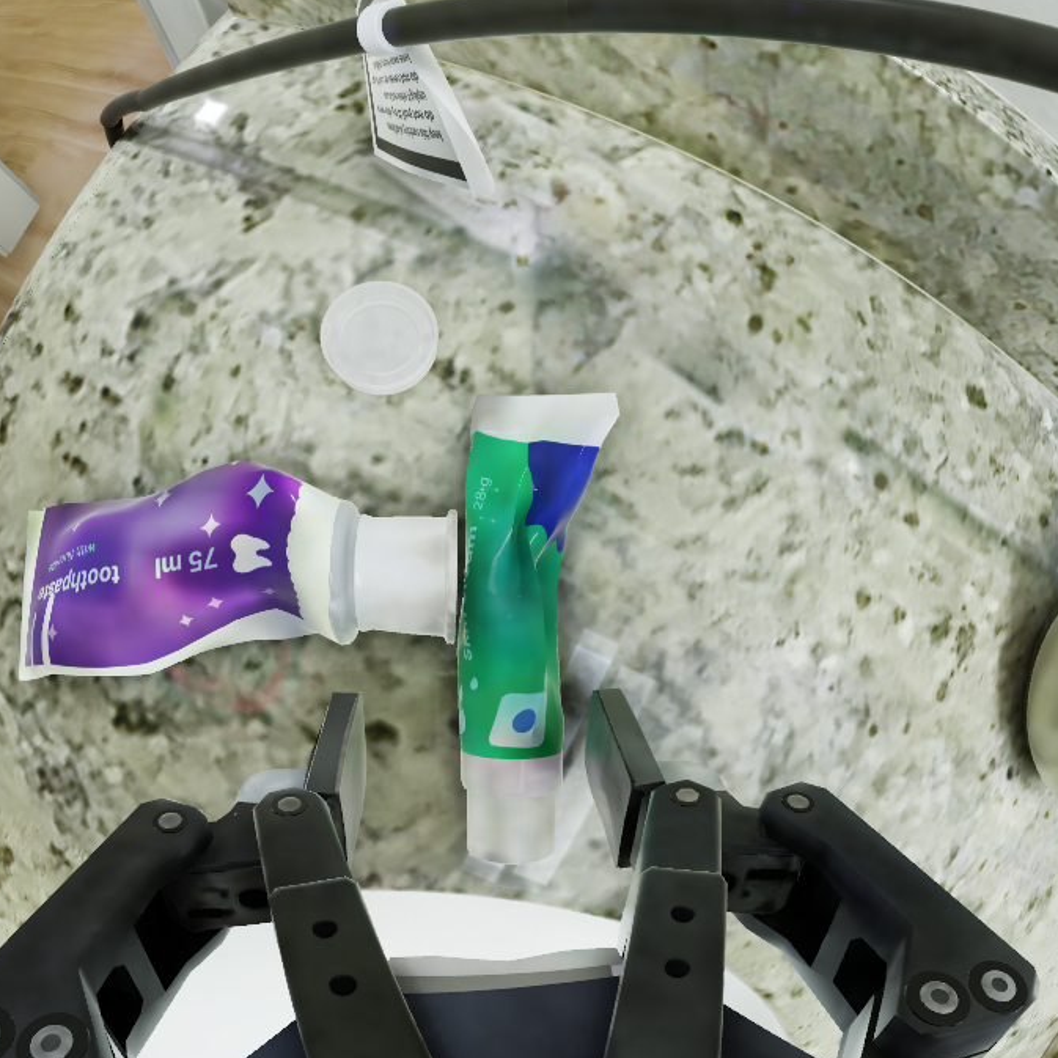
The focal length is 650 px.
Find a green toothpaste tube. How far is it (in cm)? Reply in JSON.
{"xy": [511, 744], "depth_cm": 13.8}
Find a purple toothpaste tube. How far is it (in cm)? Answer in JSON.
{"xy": [121, 621], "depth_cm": 14.4}
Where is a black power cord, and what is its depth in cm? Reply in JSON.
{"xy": [409, 140], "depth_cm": 14.8}
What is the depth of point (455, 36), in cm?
8.2
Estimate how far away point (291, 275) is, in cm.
17.9
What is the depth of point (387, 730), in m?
0.162
